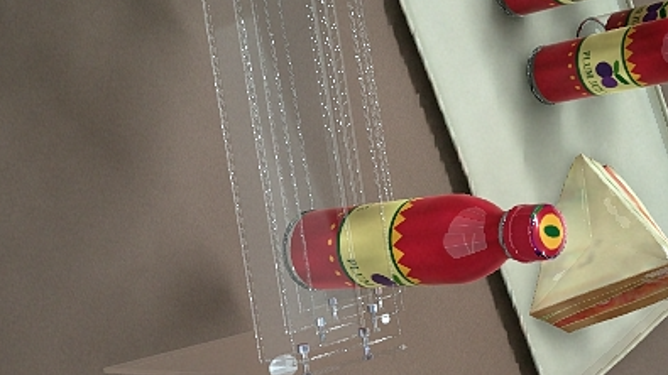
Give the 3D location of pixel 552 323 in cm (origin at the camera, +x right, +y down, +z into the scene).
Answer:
(17.6, 11.0, 99.2)

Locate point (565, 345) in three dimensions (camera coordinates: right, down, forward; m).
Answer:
(0.189, 0.129, 1.002)

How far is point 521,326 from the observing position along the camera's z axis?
0.954 metres

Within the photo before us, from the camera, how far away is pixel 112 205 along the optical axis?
75.2 cm

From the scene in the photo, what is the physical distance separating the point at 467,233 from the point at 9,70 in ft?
0.937

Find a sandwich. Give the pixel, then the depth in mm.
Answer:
[602,223], 963 mm

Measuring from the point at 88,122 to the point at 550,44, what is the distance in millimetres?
414

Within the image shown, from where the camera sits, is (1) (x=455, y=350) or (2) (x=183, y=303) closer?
(2) (x=183, y=303)

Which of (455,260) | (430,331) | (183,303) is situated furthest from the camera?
(430,331)

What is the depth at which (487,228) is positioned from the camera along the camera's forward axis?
24.38 inches

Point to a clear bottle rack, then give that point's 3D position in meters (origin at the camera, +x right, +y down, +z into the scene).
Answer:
(327, 190), at (-0.004, 0.001, 0.662)

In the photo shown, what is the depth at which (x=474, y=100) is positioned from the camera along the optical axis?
0.958 m

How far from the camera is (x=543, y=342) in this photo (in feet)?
3.234

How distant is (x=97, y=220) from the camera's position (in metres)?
0.744

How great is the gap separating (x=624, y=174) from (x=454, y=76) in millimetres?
217

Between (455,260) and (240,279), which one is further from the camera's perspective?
(240,279)

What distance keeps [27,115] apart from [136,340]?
150 millimetres

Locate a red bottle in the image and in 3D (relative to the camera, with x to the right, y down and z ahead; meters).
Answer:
(476, 244), at (0.072, 0.029, 0.622)

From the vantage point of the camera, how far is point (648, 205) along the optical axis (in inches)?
42.91

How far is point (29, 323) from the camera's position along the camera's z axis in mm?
710
